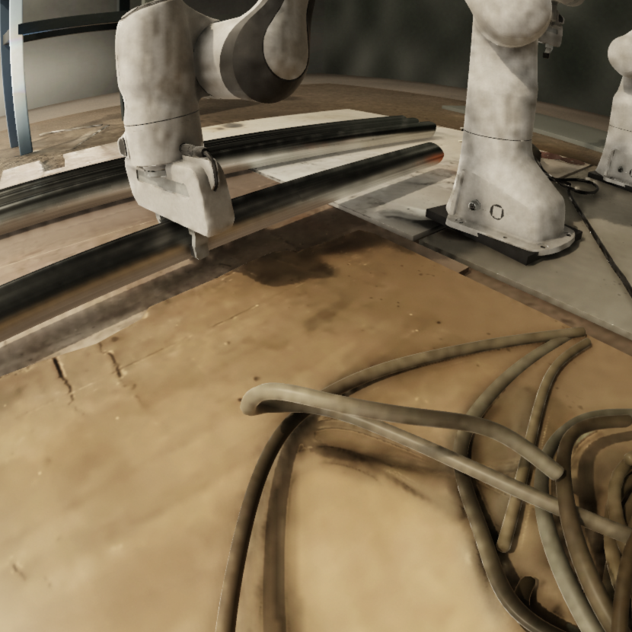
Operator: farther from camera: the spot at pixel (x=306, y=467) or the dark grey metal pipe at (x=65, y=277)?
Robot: dark grey metal pipe at (x=65, y=277)
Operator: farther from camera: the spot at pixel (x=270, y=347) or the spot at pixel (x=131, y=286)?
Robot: spot at pixel (x=131, y=286)
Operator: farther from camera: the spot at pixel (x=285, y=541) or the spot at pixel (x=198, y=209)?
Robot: spot at pixel (x=198, y=209)
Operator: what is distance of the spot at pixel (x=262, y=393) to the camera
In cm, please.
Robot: 22.8
